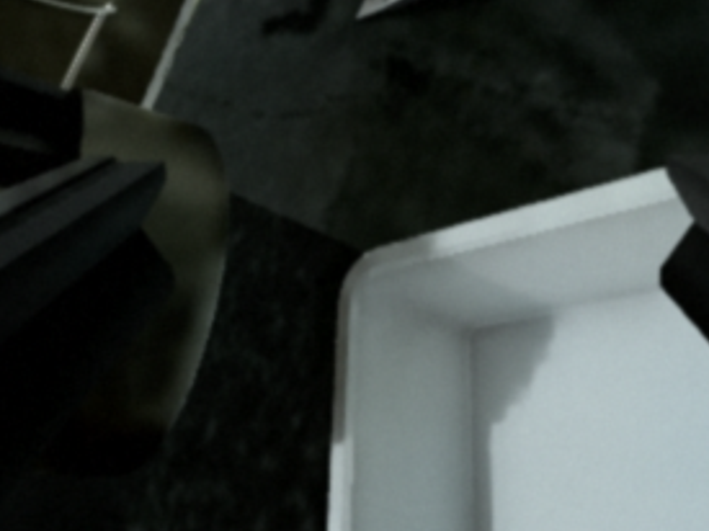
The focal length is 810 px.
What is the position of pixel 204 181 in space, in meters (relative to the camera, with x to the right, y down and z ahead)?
(-0.042, -0.025, 0.231)

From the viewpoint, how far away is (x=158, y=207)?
0.218 m

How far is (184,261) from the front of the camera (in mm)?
219

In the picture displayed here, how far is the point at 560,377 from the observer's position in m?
0.274

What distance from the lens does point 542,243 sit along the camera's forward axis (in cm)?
23.8

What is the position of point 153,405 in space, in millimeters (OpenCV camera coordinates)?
(-53, 36, 223)

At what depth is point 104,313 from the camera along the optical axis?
103 mm

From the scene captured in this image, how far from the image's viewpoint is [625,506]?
249 mm

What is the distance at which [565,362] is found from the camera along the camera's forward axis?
0.274 meters

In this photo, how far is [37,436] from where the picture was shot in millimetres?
82

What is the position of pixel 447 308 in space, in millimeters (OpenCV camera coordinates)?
(34, 14, 292)

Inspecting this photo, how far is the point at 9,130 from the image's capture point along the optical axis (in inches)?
10.39
